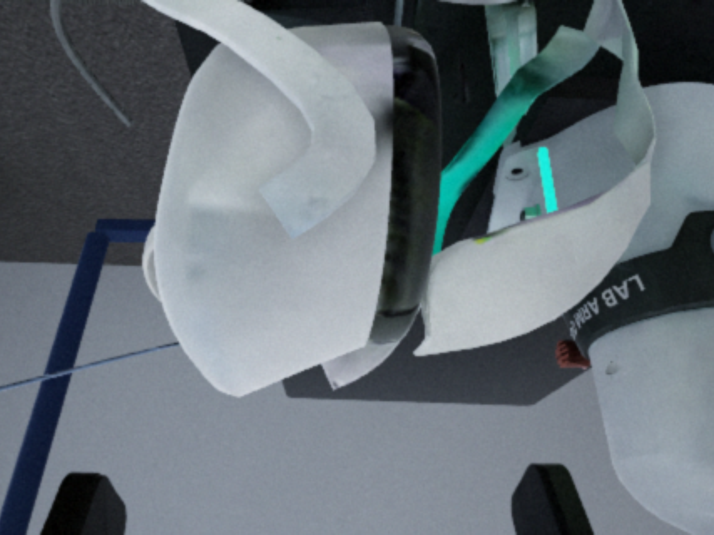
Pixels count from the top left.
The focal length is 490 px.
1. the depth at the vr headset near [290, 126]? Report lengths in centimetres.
Roughly 16.2 centimetres
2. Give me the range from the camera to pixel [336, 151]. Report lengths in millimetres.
Roughly 146 millimetres
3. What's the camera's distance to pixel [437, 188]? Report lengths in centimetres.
Roughly 17.5 centimetres
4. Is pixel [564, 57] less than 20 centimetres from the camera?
No
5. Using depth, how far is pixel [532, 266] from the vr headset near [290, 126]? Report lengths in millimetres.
Roughly 119 millimetres
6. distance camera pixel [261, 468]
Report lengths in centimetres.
Roughly 186.6 centimetres
